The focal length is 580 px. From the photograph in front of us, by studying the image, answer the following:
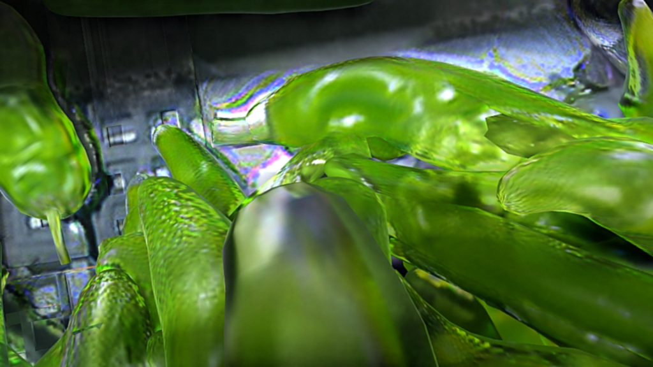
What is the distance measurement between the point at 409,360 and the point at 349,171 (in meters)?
0.132

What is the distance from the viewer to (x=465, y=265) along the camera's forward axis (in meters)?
0.200

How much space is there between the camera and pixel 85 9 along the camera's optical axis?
266mm

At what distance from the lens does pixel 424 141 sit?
240 millimetres

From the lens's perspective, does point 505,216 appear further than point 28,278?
No

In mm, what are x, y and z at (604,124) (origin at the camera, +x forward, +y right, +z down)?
(190, 92, -19)

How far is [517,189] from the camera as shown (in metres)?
0.150

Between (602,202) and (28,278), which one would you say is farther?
(28,278)

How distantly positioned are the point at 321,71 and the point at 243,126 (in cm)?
4.4

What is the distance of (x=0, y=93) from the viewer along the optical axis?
251mm

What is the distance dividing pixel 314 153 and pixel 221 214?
0.084 metres

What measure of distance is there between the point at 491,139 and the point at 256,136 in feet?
0.339

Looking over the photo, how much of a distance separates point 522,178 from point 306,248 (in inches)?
2.99

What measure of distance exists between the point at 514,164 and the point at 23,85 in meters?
0.213

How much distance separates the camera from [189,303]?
14.4 cm

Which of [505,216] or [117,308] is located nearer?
[117,308]

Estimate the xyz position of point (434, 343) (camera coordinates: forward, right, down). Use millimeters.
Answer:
(171, 32, 48)

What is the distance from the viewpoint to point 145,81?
0.281 metres

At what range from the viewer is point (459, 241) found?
0.659 feet

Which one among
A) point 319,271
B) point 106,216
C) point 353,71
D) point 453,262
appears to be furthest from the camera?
point 106,216

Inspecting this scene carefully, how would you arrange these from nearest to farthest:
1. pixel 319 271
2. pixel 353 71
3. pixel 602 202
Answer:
pixel 319 271 → pixel 602 202 → pixel 353 71

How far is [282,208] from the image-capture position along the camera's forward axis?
10.6 cm

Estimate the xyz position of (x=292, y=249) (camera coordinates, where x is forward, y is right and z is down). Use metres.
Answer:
(0.100, -0.006, 0.011)
